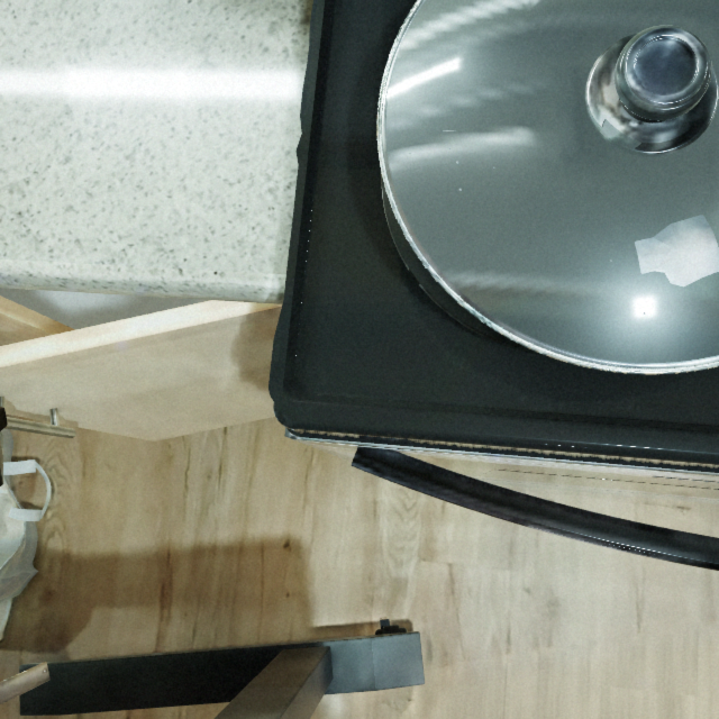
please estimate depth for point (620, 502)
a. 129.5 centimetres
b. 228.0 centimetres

a.

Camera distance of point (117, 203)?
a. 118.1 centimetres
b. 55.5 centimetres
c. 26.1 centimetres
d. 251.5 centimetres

b.

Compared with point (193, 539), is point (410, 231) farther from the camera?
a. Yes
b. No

b.

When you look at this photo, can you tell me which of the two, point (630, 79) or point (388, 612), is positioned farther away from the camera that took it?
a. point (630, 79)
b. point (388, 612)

b.

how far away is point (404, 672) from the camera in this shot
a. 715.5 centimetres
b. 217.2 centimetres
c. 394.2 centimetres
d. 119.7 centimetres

d.

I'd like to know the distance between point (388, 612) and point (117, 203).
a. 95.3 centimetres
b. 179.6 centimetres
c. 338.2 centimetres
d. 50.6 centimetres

a.

